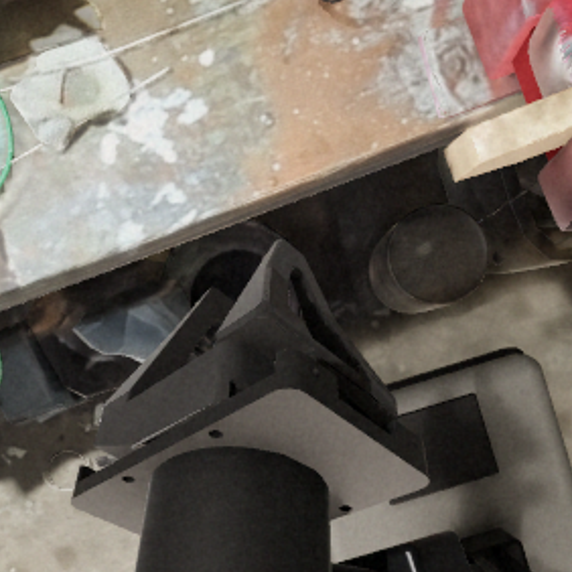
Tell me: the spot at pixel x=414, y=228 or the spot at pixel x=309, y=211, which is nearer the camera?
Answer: The spot at pixel x=414, y=228.
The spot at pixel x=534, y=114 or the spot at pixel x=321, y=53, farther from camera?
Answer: The spot at pixel x=321, y=53.
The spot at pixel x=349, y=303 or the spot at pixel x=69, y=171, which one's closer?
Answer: The spot at pixel x=69, y=171.
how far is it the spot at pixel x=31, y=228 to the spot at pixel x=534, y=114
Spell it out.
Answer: Twenty-eight centimetres.
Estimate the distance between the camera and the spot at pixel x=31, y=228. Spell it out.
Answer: Thirty-nine centimetres.
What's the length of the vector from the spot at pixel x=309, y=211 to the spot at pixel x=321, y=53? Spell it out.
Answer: Ninety-four centimetres.
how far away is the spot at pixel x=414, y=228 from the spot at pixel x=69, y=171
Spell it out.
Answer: Eighty-four centimetres.
